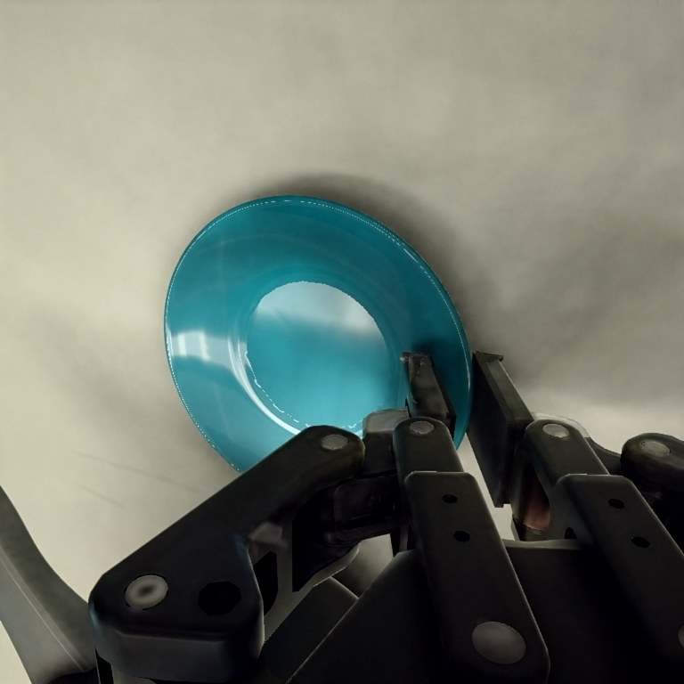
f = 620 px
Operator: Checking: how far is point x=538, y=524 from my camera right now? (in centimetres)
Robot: 13.1 centimetres from the camera.
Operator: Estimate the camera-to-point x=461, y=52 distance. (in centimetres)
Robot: Close to 15.0 centimetres.
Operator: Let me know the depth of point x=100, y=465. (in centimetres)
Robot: Somewhere near 24.9 centimetres.
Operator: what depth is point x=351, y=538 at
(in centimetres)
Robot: The camera is 12.5 centimetres from point x=351, y=538.
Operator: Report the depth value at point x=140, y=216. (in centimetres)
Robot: 20.1 centimetres, roughly.
